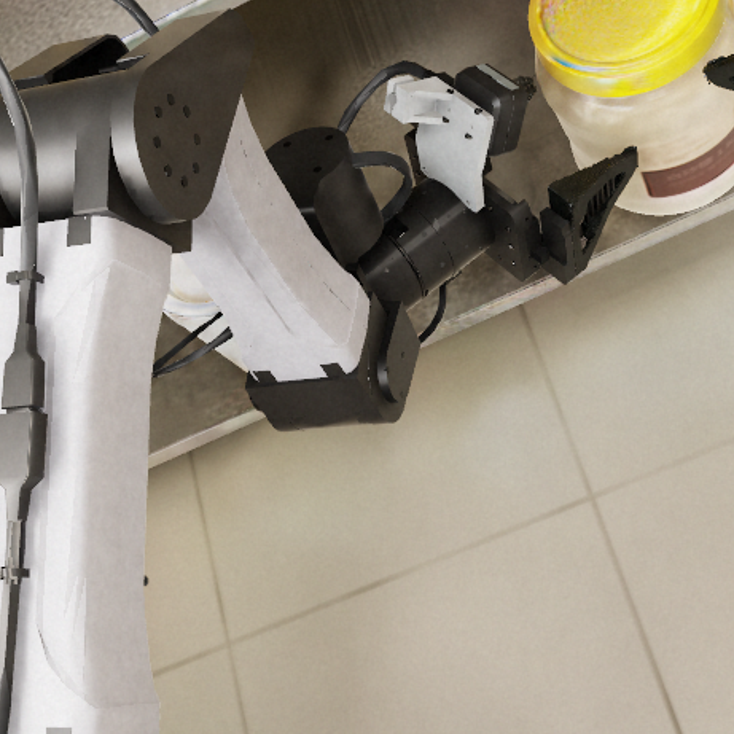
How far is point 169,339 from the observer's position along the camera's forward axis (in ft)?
3.406

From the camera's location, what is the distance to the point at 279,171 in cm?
74.6

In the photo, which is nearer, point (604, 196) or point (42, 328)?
point (42, 328)

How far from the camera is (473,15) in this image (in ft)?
3.446

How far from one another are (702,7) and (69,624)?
50.9 cm

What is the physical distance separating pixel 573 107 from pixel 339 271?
20.8cm

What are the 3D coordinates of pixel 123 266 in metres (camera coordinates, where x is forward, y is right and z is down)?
(0.515, -0.092, -0.038)

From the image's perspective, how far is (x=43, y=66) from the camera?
1.885 feet

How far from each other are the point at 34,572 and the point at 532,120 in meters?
0.610

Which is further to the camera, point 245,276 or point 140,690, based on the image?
point 245,276

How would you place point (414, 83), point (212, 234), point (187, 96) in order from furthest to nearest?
point (414, 83) > point (212, 234) > point (187, 96)

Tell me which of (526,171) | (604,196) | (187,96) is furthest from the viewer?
(526,171)

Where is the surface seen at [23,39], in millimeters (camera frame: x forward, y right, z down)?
(777, -197, -188)

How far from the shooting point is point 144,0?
29.58 inches

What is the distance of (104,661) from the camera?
19.25 inches

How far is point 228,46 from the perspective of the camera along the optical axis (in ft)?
1.901

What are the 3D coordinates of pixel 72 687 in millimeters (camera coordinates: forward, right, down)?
(477, -101, 110)

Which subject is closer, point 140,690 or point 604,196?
point 140,690

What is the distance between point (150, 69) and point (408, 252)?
0.297m

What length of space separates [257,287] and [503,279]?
1.059ft

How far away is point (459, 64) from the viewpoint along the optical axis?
103.6 cm

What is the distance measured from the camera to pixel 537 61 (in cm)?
84.6
